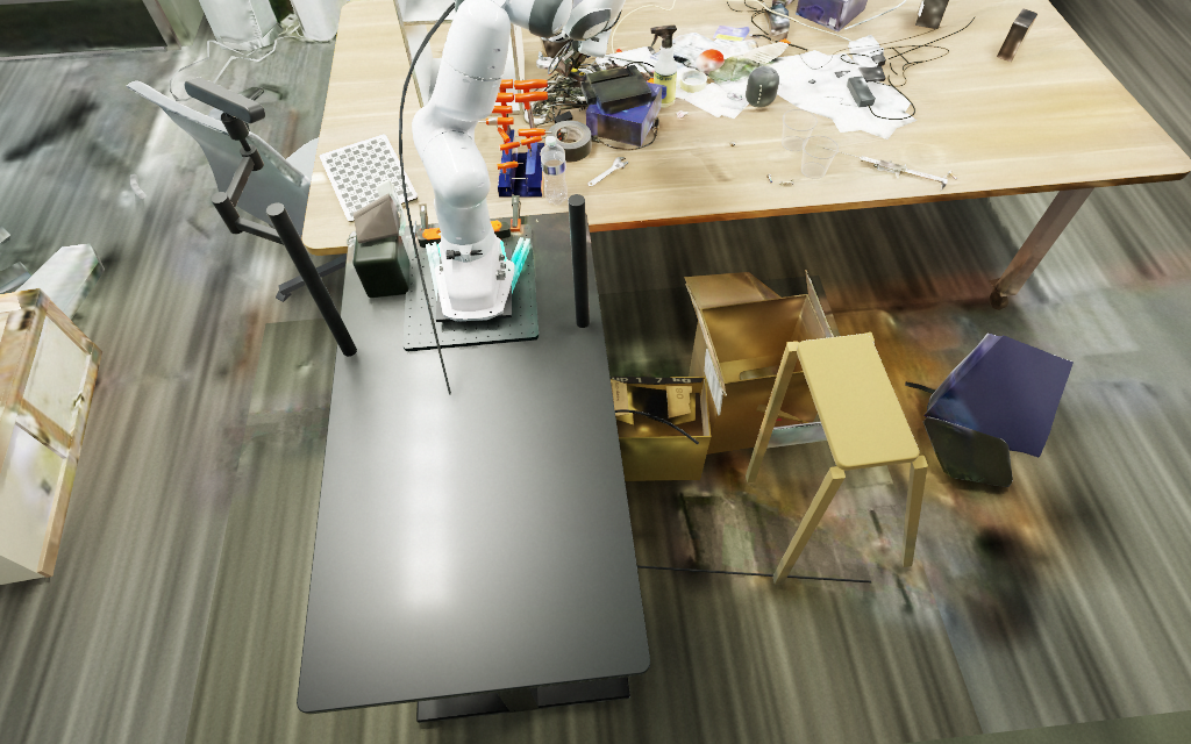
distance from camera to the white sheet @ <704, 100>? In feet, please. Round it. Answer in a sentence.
I'd estimate 7 ft.

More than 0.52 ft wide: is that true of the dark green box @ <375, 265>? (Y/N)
N

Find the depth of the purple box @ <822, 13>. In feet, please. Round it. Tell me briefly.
Roughly 8 ft.

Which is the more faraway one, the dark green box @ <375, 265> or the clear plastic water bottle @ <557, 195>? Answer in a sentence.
The more distant is the clear plastic water bottle.

